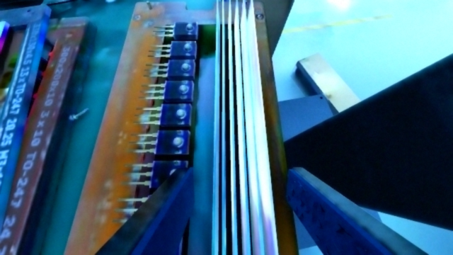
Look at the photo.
Query: Operator question: is the reddish-brown flat plate @ (21,231) on the right of the gripper? (yes/no)
Result: No
Query: Is the robot's tool lined up with the silver finned metal bar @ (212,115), allowing 0.7 inches of error? (yes/no)
Result: No
Query: Checking alignment with the orange-brown jig @ (132,66): does the arm go left or right?
Result: Hmm, left.
Query: right of the claw: the spot at pixel (451,182)? (yes/no)
Result: Yes
Query: If the gripper moves 1.8 inches in the direction it points, is it still short of the dark grey slotted plate @ (38,18), or not? (yes/no)
Result: Yes
